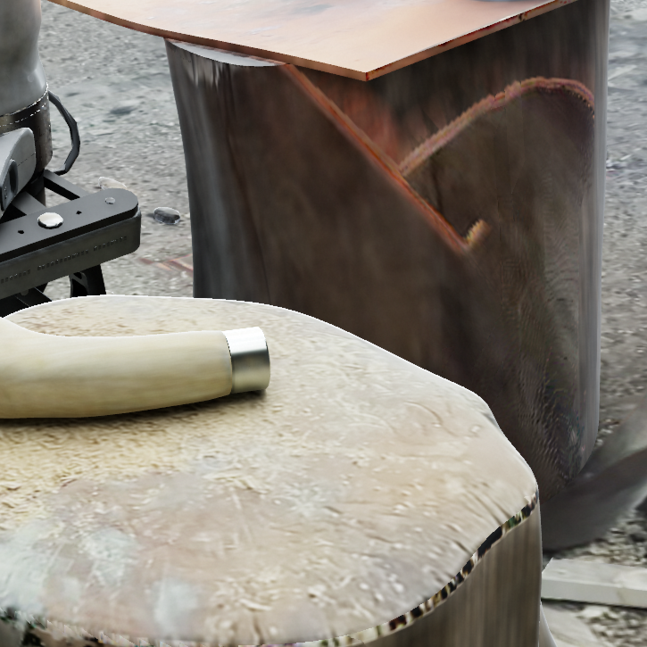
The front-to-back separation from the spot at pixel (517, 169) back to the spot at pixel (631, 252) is 0.4 m.
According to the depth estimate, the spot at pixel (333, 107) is 1.2 m from the camera.
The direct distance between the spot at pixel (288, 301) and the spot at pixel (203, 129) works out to 0.1 m.
